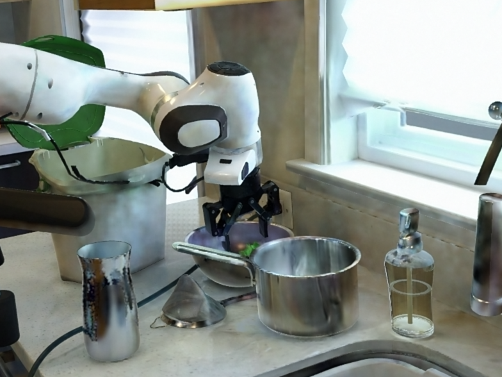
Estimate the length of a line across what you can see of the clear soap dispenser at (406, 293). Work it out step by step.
True span ≈ 6.2 cm
Opposite edges: (389, 293), (432, 294)
Span in pixels = √((432 - 389)² + (294 - 293)²) = 43 px
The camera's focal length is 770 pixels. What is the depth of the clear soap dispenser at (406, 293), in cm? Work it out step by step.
Distance from the camera = focal length × true span / span in pixels = 770 × 6.2 / 43 = 111.0 cm
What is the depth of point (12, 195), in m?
0.658
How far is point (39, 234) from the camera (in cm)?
172.9
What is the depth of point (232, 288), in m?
1.363
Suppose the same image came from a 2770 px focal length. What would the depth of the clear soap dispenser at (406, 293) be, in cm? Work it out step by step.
Distance from the camera = focal length × true span / span in pixels = 2770 × 6.2 / 43 = 399.4 cm
